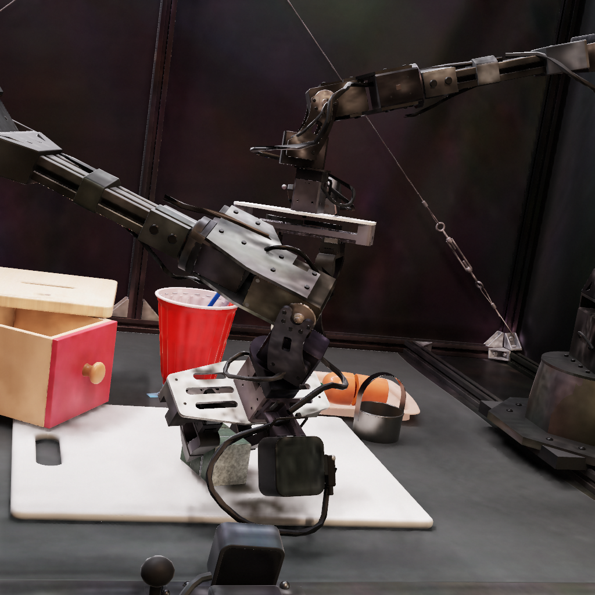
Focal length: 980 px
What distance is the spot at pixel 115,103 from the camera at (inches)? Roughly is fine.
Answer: The distance from the camera to the spot at pixel 115,103 is 53 inches.
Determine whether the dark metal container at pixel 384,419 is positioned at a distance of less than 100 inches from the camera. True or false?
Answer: true
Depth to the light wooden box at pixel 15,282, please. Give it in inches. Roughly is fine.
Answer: From the lens, the light wooden box at pixel 15,282 is about 42 inches away.
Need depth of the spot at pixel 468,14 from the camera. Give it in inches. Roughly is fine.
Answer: The scene depth at the spot at pixel 468,14 is 57 inches.
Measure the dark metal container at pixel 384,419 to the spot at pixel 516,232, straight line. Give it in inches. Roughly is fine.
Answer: distance from the dark metal container at pixel 384,419 to the spot at pixel 516,232 is roughly 23 inches
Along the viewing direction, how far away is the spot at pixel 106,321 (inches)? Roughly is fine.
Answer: Seen from the camera, the spot at pixel 106,321 lies at a depth of 40 inches.
